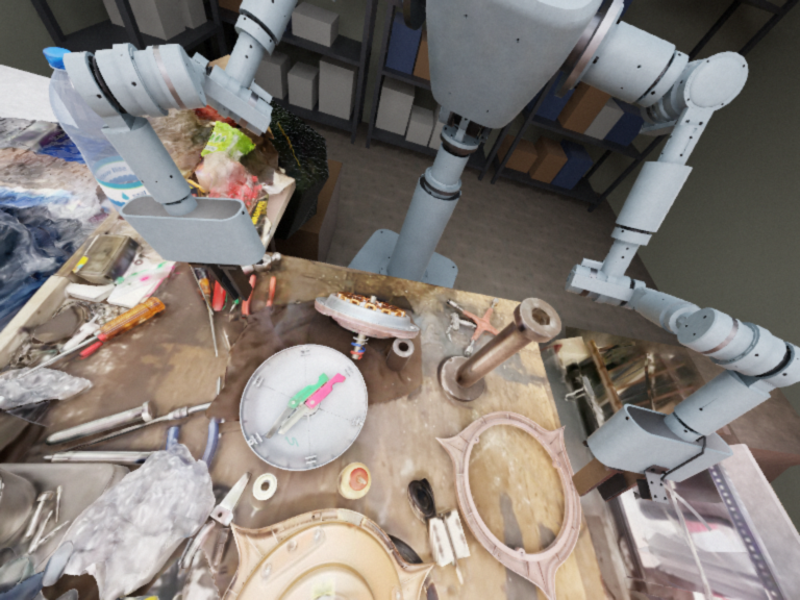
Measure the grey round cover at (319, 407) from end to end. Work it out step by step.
Physical size ≈ 20.4 cm
Edges: (239, 407), (367, 407)
Size in the image = 367 - 239 = 128 px
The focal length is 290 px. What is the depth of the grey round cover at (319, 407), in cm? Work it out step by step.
Distance = focal length × physical size / size in the image = 290 × 20.4 / 128 = 46.2 cm
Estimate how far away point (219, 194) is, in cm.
68.1
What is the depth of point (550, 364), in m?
1.783
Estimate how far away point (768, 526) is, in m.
0.877
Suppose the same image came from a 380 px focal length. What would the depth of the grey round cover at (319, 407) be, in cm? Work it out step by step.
Distance = focal length × physical size / size in the image = 380 × 20.4 / 128 = 60.6 cm
